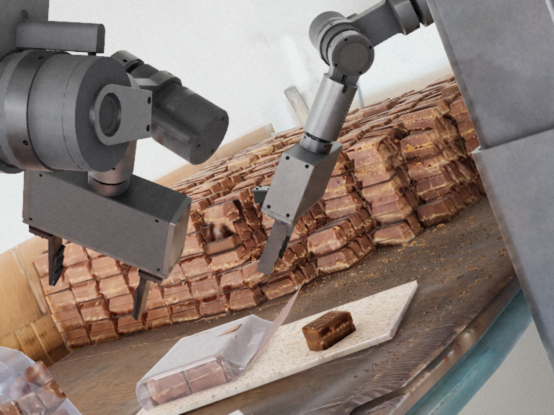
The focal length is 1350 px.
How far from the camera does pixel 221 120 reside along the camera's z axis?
1.217 metres

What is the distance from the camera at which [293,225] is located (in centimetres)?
173.3

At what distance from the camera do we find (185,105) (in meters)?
1.202

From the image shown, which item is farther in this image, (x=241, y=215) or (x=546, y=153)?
(x=241, y=215)

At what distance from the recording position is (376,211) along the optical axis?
206.6 cm

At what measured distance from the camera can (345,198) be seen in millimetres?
2057

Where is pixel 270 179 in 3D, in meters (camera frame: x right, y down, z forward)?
(-0.010, -0.043, 2.058)

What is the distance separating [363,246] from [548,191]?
0.696m

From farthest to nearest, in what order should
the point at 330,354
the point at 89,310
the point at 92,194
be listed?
the point at 89,310 → the point at 330,354 → the point at 92,194

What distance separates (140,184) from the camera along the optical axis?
135.0cm

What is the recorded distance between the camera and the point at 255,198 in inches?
69.80

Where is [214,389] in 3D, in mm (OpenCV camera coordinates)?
(-72, 210, 1554)

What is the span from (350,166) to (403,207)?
10.5 centimetres

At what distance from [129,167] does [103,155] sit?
41.5 centimetres

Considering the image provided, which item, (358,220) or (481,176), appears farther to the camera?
(358,220)

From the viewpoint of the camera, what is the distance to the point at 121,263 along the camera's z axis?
208.0cm

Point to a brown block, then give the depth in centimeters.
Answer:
[252,274], 179.5 centimeters

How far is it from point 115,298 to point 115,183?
805mm
